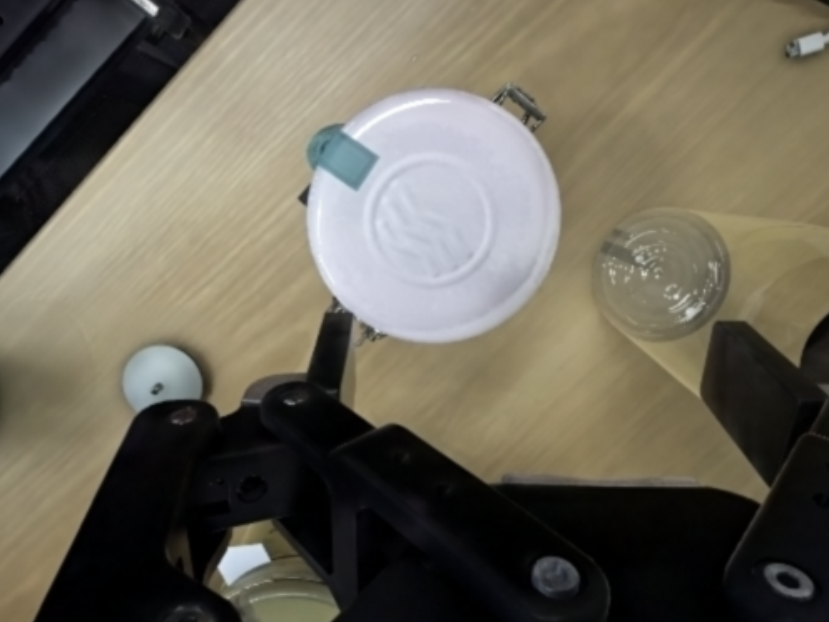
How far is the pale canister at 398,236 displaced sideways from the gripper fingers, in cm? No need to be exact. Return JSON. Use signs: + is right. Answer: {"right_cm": -3}
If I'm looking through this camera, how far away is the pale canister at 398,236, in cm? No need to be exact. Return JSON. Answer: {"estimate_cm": 24}
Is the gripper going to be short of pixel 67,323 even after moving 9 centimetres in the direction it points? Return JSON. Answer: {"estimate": true}
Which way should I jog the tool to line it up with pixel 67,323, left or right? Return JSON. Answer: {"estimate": "left"}
